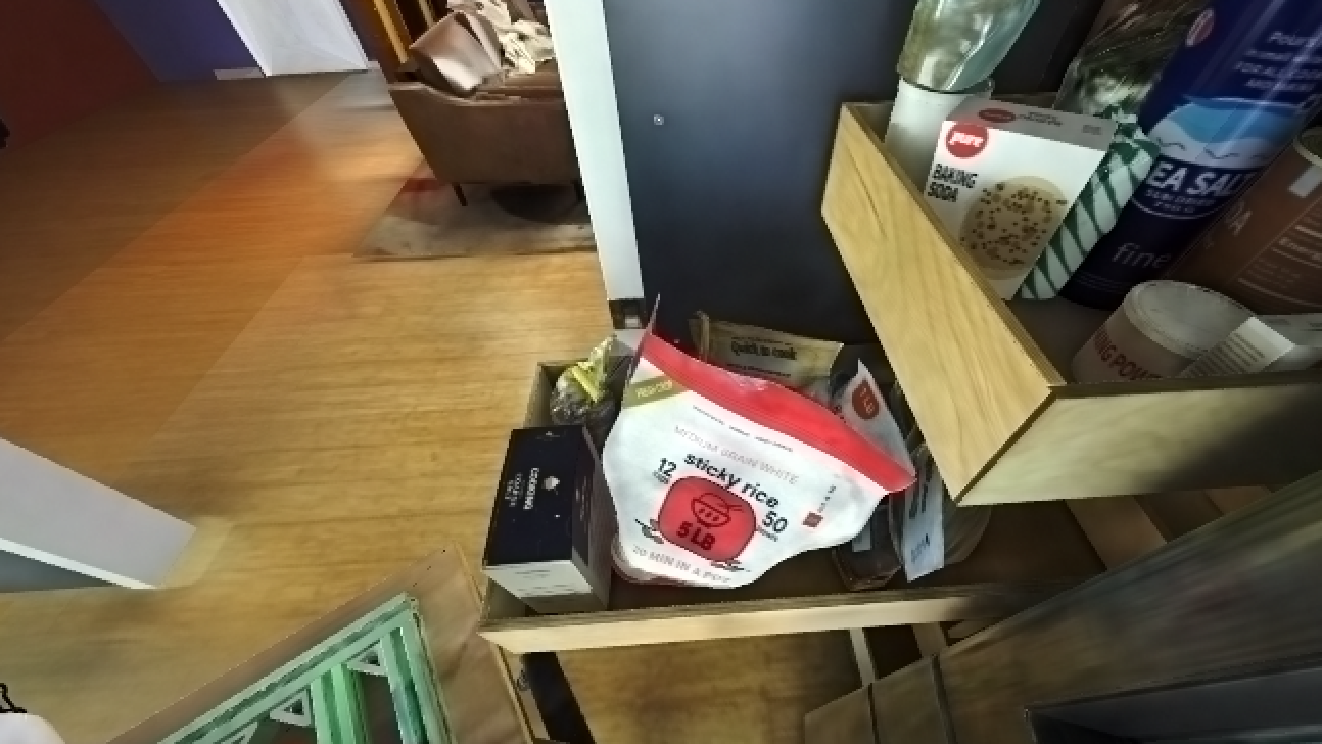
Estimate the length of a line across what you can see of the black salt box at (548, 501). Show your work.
Physical size ~ 20.0 cm
Edge pixels: (544, 612), (552, 425)
Apparent size = sqrt((552 - 544)**2 + (612 - 425)**2) = 187 px
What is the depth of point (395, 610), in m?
0.592
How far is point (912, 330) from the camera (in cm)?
30.1
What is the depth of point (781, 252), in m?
0.547
